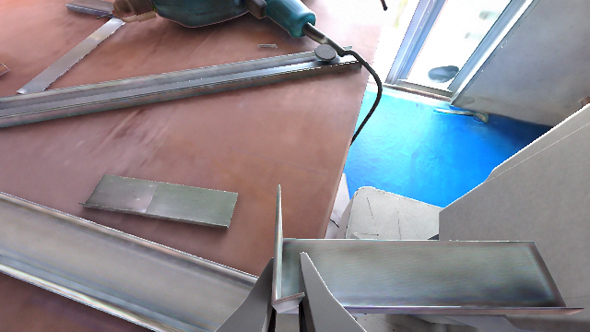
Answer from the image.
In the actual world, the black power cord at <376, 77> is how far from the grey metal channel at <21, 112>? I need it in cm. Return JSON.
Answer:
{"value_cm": 41.1}
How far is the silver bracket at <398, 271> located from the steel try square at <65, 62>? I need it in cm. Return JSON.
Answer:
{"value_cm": 44.5}
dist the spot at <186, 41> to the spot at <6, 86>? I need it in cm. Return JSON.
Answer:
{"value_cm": 21.7}
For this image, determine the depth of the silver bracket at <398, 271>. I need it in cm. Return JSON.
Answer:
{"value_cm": 14.2}
